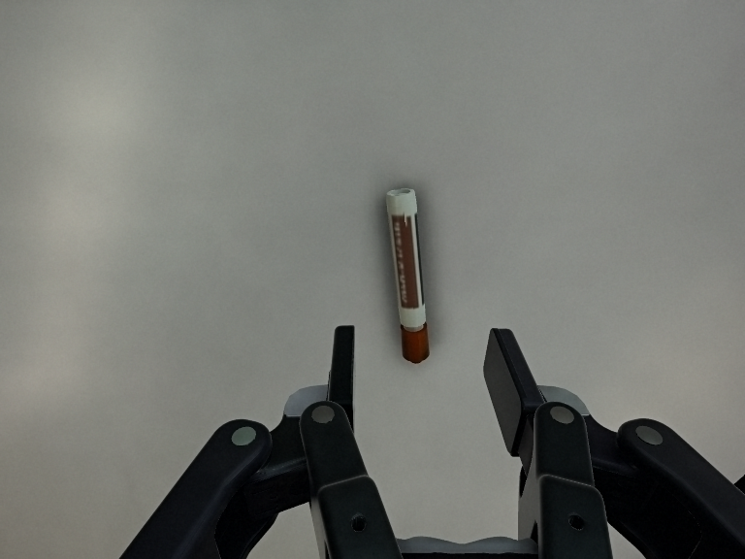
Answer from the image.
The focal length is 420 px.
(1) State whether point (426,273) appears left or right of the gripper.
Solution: right
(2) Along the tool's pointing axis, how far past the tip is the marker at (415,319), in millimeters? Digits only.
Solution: 108
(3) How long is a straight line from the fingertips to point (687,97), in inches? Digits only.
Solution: 8.6
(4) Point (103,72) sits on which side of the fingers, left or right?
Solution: left
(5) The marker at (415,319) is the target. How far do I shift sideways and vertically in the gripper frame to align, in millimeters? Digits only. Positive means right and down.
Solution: 11, 62
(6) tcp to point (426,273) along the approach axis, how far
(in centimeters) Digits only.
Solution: 12.8
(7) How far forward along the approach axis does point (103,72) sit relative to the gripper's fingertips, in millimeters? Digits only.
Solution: 142
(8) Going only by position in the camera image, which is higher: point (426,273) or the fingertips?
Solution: point (426,273)
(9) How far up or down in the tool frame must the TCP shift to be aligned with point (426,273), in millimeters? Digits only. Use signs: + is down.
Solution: 39
